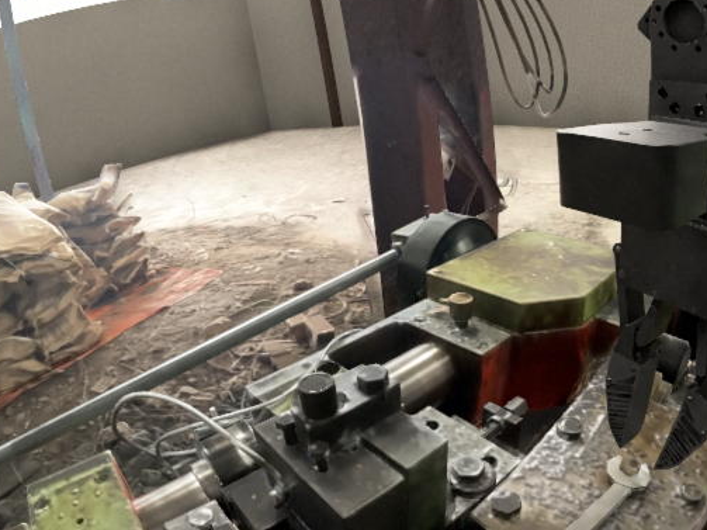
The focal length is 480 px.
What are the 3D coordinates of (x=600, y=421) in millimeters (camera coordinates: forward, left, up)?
(344, -208, -122)

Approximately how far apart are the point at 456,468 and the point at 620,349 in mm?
152

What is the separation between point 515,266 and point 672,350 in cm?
22.4

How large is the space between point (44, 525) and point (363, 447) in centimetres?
27.5

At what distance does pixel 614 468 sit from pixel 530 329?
221 mm

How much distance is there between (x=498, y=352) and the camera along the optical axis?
0.489 metres

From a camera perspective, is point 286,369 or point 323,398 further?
point 286,369

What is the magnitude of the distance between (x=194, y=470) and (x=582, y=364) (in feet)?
1.447

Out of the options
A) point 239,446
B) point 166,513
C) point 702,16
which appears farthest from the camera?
point 166,513

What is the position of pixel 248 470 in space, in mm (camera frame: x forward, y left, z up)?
(368, 87, -173)

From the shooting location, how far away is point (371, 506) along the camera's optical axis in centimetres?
23.9

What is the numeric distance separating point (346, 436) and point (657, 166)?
0.226 metres

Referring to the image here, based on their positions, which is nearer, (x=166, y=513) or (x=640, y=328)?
(x=640, y=328)

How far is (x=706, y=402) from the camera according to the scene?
0.205 m

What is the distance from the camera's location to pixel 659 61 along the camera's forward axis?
0.561 ft

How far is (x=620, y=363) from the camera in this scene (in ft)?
0.845

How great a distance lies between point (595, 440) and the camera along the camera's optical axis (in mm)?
328

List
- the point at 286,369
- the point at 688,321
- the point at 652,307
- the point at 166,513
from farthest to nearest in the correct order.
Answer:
the point at 688,321
the point at 286,369
the point at 166,513
the point at 652,307

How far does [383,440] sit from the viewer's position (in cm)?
27.4

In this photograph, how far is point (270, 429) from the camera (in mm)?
306

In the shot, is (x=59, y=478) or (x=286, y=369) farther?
(x=286, y=369)

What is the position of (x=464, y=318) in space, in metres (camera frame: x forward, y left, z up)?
(0.513, -0.123, -0.057)

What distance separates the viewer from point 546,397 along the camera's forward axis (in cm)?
52.4
